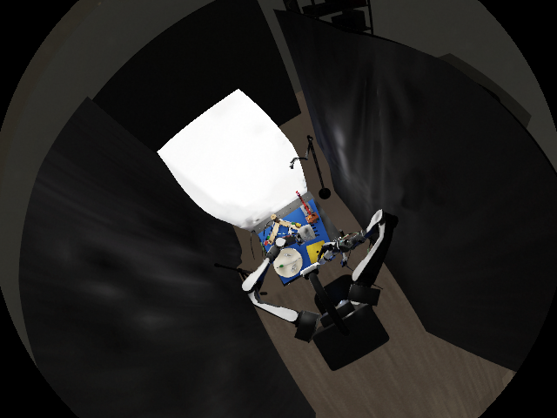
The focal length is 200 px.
What's the distance to the plate near (278,261) from the camera position in cm? Roughly is fine. 132 centimeters
Less than 90 centimeters between the lens and pixel (312,243)? Reply YES or NO. NO
What's the depth to pixel (363,274) in cm? Roughly is fine. 76 centimeters
Who is nearer to the camera, pixel (386,226) or pixel (344,297)? pixel (386,226)
